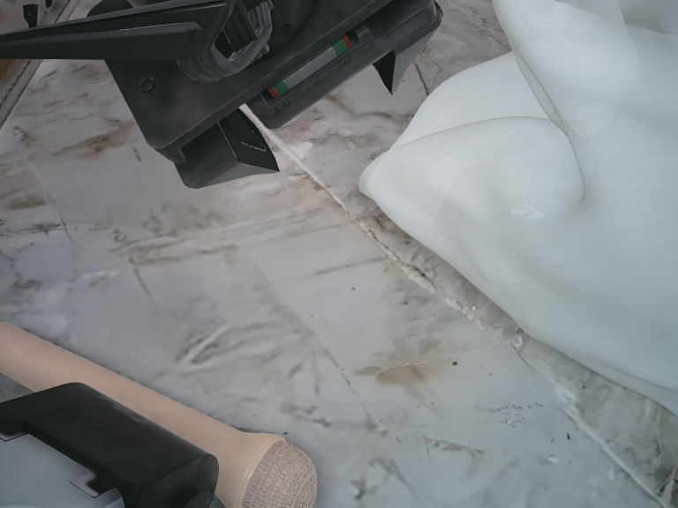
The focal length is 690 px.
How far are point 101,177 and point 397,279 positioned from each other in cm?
24.7

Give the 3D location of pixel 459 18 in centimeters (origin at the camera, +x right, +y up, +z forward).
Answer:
(11.0, 21.6, 63.6)

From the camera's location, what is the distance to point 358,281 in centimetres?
48.1

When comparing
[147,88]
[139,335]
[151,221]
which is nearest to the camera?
[147,88]

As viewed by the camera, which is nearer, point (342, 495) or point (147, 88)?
point (147, 88)

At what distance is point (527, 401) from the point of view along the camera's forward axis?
1.405ft

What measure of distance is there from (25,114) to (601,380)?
49.7cm

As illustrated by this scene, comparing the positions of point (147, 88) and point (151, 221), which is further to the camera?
point (151, 221)

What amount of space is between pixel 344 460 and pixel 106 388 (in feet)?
0.481

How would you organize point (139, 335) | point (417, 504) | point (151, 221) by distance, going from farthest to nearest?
point (151, 221) > point (139, 335) > point (417, 504)

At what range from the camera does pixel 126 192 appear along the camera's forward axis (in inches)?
21.02

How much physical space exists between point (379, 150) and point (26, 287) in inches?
11.01

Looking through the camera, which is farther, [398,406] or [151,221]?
[151,221]

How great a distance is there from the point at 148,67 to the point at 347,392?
0.263 m

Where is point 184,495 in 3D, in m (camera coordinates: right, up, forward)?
(-0.059, -0.093, 0.266)

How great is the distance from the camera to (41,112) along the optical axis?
0.587m

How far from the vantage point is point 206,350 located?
1.495 feet

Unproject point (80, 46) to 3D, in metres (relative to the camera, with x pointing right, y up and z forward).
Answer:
(-0.052, 0.041, 0.139)

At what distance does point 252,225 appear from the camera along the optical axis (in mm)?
512

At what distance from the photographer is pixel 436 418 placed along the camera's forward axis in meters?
0.424

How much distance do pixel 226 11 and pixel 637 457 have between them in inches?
14.84

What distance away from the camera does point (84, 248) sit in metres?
0.506

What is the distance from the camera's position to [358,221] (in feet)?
1.673
